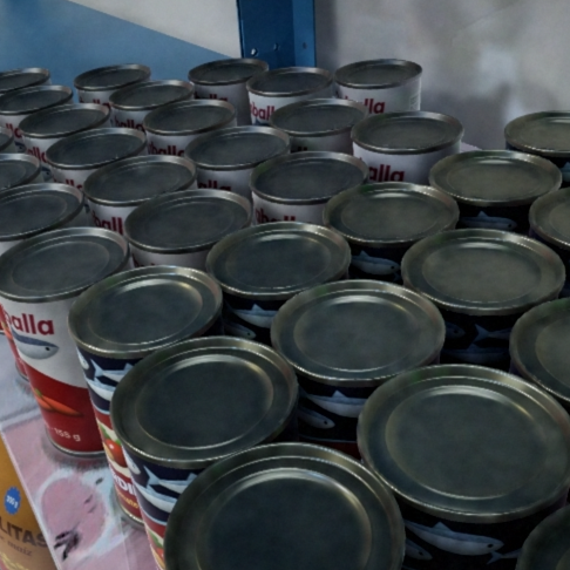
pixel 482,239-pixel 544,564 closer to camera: Pixel 544,564.
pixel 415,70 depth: 460 millimeters.
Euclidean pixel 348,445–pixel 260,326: 58 millimeters.
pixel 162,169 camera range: 358 millimeters.
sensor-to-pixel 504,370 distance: 238 millimeters.
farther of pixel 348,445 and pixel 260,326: Pixel 260,326.
